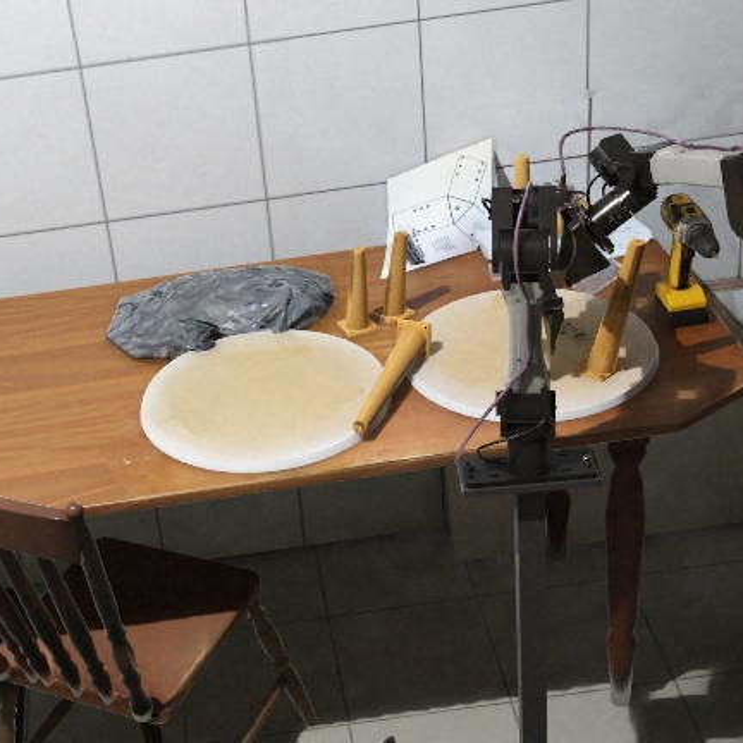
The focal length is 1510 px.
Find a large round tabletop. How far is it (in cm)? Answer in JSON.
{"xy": [312, 420], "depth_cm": 251.0}
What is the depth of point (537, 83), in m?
2.94
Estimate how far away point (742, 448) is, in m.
3.29
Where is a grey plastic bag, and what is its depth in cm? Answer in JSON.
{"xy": [262, 296], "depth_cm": 282.0}
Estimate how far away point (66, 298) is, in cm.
302.6
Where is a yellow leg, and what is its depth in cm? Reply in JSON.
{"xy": [394, 296], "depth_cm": 276.6}
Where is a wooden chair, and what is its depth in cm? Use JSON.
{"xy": [107, 623], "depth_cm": 228.4}
